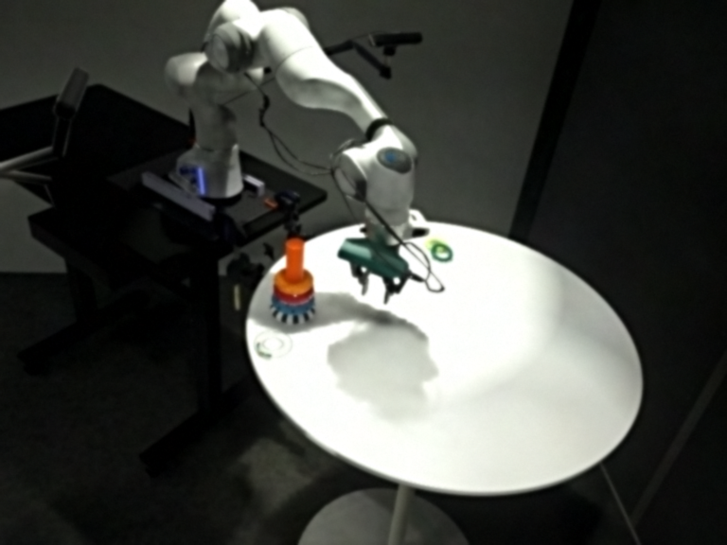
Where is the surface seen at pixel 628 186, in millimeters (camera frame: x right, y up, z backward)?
(987, 320, -2448)

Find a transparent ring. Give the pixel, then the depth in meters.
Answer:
(276, 353), 1.386 meters

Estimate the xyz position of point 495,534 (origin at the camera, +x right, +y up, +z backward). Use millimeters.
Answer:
(467, -925, -2319)

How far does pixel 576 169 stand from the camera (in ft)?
9.421

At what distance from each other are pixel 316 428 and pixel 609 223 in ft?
5.775

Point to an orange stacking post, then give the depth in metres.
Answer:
(296,254), 1.414 metres

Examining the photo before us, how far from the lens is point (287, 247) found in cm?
141.2

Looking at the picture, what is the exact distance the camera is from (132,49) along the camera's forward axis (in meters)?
2.654

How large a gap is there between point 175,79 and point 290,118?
128.7 cm

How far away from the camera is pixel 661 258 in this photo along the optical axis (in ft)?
7.322

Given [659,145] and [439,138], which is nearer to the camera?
[659,145]

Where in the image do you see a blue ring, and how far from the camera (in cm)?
(279,305), 147.5 cm

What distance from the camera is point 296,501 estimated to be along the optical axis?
7.698ft

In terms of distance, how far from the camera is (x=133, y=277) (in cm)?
222.0

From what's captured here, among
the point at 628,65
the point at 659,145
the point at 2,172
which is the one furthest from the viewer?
the point at 628,65

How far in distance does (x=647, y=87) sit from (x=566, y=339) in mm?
1247

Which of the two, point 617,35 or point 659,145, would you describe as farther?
point 617,35

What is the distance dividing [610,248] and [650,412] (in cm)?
65.0

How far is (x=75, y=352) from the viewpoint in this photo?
9.291ft

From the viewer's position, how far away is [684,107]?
2.116m
